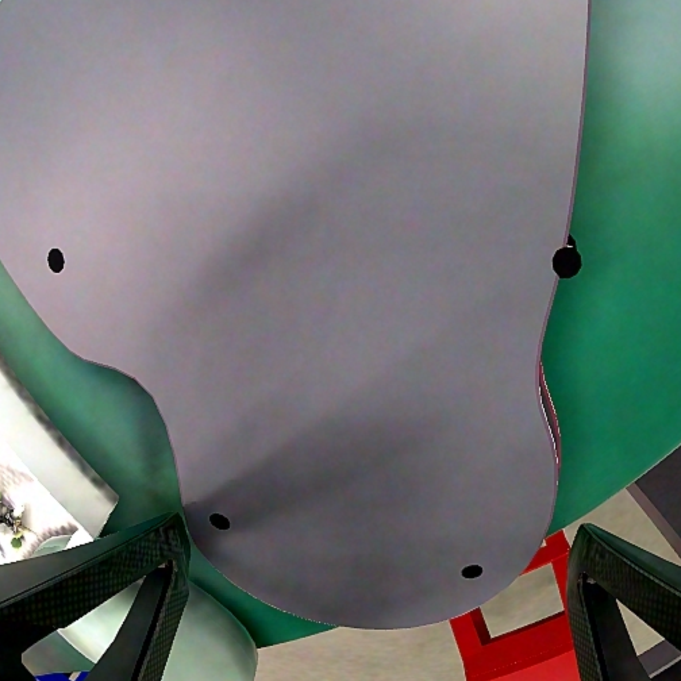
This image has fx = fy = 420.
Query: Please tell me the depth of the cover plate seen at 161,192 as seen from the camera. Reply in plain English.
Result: Looks like 6.5 centimetres.
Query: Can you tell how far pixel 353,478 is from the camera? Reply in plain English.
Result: It's 7.9 centimetres away.
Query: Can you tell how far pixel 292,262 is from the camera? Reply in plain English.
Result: About 6.6 centimetres from the camera.
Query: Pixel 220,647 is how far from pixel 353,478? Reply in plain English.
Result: Close to 8.2 centimetres.
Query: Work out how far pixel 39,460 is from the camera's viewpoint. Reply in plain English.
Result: About 8.3 centimetres.
